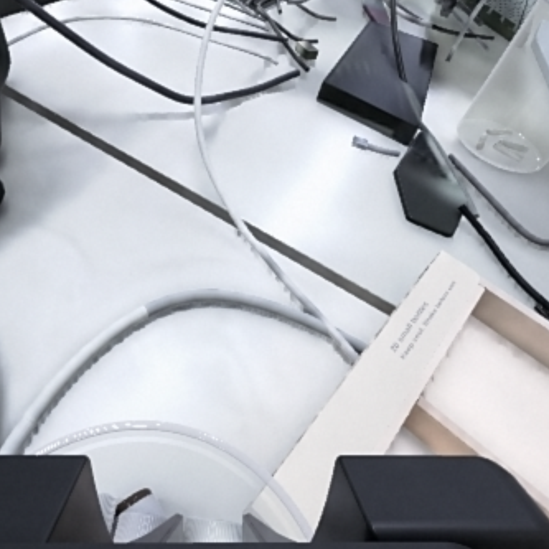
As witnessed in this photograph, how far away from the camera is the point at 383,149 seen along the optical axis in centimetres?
40.4

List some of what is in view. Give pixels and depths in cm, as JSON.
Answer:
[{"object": "flat black box", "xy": [394, 104], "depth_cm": 42.9}, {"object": "clear container", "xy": [520, 89], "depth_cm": 39.4}, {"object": "black power adapter", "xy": [437, 185], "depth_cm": 38.9}]

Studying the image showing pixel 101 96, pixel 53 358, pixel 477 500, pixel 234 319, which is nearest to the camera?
pixel 477 500

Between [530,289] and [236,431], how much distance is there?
0.816 feet

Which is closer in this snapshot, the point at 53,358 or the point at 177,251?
the point at 53,358

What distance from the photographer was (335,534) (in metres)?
0.05

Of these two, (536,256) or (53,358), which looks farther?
(536,256)

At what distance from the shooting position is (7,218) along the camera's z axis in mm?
250

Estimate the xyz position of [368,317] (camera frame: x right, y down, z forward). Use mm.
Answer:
(57, 27, 284)

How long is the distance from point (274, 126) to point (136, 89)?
136mm

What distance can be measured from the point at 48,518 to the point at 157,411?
18.1 centimetres

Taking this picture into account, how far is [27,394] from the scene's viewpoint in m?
0.19

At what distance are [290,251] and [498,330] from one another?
138 mm

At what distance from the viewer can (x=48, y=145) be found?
0.982 feet

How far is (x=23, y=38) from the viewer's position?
37.7cm

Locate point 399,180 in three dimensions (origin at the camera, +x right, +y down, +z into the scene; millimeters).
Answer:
(105, -85, 379)

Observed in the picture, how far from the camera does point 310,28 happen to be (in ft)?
1.84

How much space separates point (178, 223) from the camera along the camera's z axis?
0.29 m
